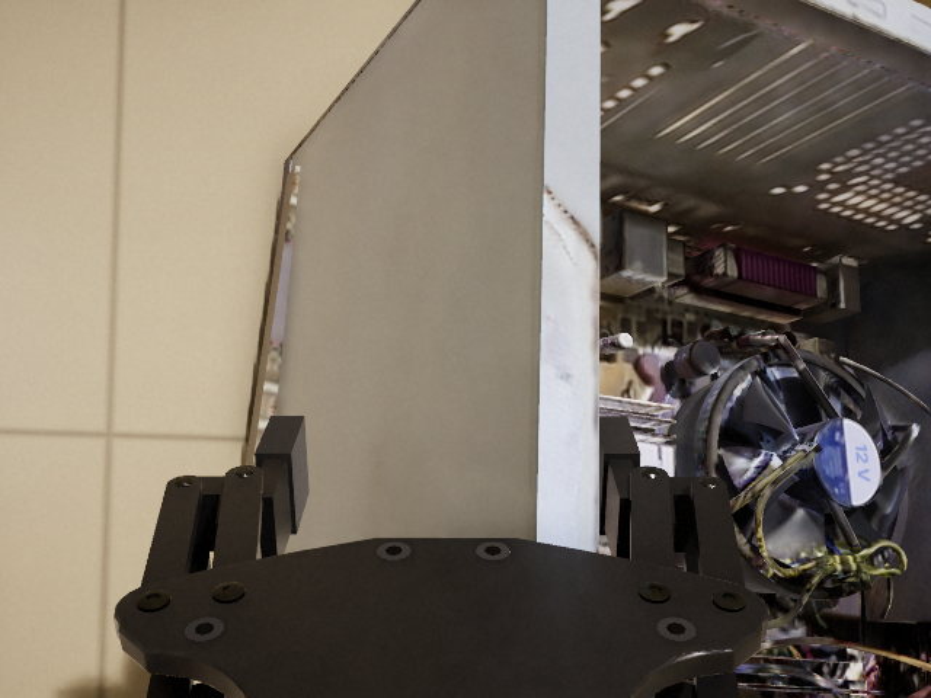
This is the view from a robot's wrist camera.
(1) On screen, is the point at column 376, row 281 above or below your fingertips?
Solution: above
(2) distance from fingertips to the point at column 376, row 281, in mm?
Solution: 68 mm
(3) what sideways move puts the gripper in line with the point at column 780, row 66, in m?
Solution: 0.094 m to the right
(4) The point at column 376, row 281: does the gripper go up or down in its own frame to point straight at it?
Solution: up
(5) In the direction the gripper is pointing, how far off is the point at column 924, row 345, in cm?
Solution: 20.3 cm
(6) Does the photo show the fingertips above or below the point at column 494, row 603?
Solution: above
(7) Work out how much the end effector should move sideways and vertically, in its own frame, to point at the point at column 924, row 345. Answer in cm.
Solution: 19.3 cm to the right and 5.2 cm down
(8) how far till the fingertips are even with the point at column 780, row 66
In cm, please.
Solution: 11.2 cm
